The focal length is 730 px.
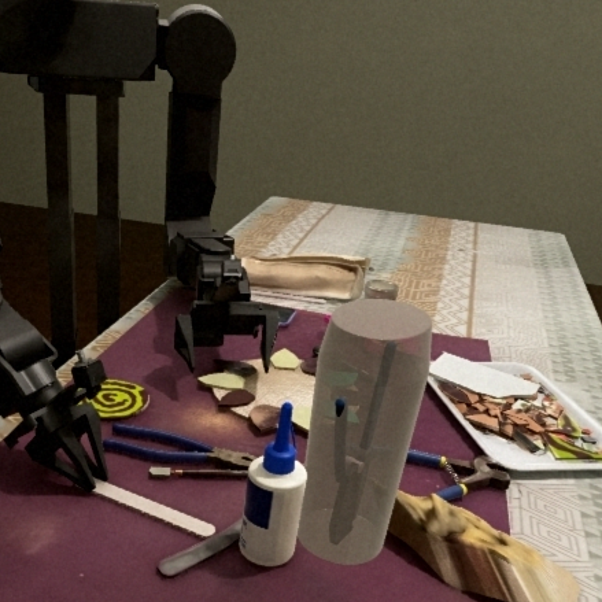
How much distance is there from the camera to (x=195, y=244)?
121.7 centimetres

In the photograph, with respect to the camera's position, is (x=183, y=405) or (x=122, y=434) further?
(x=183, y=405)

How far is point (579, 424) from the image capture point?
3.451 ft

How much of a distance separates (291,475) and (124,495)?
0.212 meters

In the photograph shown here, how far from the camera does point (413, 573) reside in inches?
28.23

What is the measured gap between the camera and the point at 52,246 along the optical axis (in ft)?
4.576

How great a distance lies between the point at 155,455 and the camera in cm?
83.7

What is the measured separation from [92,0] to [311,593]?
94.5 centimetres

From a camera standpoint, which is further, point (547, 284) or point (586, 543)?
point (547, 284)

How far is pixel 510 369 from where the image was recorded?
3.916 ft

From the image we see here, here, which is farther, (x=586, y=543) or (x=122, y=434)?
(x=122, y=434)

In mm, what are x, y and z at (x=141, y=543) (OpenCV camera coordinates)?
(-161, 246, 703)

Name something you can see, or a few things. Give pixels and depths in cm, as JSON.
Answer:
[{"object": "white glue bottle", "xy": [265, 547], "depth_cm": 68.4}, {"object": "white nail file", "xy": [209, 530], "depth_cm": 72.9}, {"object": "tall translucent container", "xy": [343, 521], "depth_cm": 69.2}, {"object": "crumpled rag", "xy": [442, 538], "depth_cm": 71.7}, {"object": "purple work mat", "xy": [56, 530], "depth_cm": 70.4}]

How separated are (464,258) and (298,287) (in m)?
0.549

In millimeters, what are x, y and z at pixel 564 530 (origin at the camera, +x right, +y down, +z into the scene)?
(290, 256, 823)

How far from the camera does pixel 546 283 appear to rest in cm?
168.4

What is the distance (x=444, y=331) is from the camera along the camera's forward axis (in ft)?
4.425

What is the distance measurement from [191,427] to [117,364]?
0.210 m
